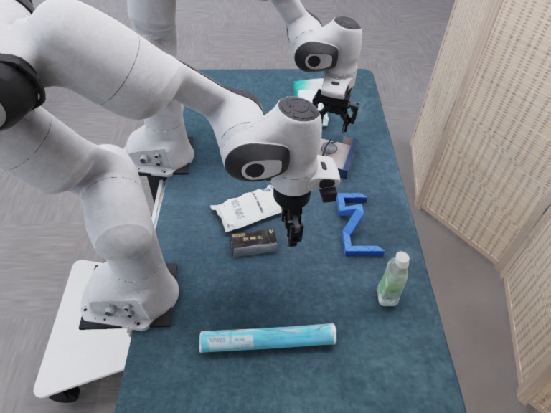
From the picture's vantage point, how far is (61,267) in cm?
201.0

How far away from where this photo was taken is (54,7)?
52.2cm

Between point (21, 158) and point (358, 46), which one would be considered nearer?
point (21, 158)

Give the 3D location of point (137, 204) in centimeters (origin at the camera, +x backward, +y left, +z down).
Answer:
(-77.3, 23.7, -0.3)

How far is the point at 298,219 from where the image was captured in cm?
93.2

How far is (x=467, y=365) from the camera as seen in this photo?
1745 millimetres

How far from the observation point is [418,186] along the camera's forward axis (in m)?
2.284

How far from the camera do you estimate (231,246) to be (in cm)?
117.2

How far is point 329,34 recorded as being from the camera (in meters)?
1.127

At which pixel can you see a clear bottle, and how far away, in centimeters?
(396, 285), 100.6 centimeters

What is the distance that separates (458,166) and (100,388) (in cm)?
169.0

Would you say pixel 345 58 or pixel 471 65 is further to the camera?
pixel 471 65

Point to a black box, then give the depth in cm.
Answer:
[265, 240], 115.3 cm

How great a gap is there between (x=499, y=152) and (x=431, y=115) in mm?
511

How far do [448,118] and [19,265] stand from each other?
77.50 inches

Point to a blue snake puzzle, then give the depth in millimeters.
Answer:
(352,226), 1185 millimeters

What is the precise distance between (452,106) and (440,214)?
1.842 ft

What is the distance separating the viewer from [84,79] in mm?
557

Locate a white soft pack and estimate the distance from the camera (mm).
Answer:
(262, 209), 1242 mm

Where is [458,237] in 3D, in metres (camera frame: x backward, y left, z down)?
(-2.165, -0.879, 0.150)

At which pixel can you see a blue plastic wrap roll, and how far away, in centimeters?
(288, 335), 97.5 centimeters

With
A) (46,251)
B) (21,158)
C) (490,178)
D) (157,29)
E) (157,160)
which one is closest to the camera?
(21,158)
